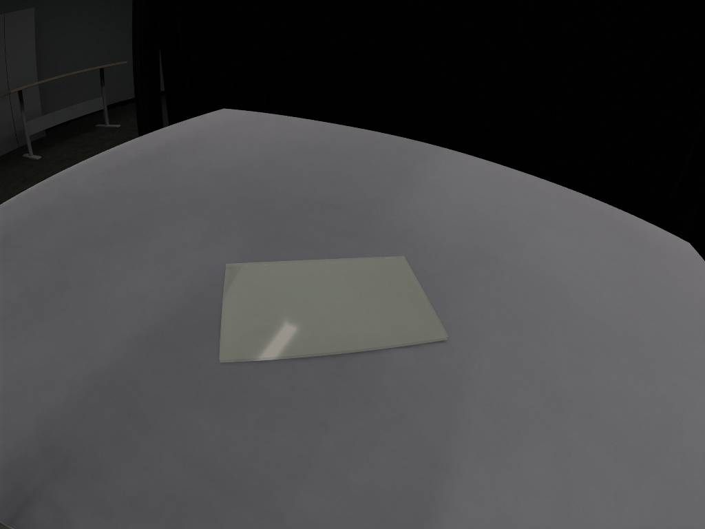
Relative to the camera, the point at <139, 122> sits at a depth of 1.050 m.
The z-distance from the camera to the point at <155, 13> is 0.830 m.
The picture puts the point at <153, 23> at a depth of 0.841 m.
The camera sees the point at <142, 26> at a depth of 0.813 m.
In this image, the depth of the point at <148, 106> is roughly 1.004 m.
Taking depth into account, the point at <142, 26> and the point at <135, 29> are 0.041 m apart.
